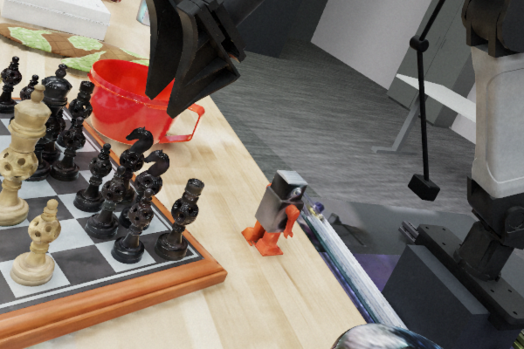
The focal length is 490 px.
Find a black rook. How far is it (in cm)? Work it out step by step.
Position in the image: (186, 215)
Edge pixels: (165, 259), (201, 181)
Size in the image = sqrt((201 - 165)^2 + (259 - 181)^2) = 86 px
Actual size: about 8.1 cm
Distance = focal length * actual size / size in the image = 490 * 8.1 / 86 = 46.2 cm
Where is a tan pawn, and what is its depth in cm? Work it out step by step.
Position in the image: (32, 265)
Edge pixels: (25, 286), (56, 214)
Size in the image = sqrt((56 - 25)^2 + (286 - 214)^2) = 78 px
Actual size: about 5.8 cm
Distance = focal length * actual size / size in the image = 490 * 5.8 / 78 = 36.4 cm
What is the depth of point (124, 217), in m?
0.479
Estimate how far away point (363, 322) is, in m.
0.525
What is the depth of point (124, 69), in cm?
74.9
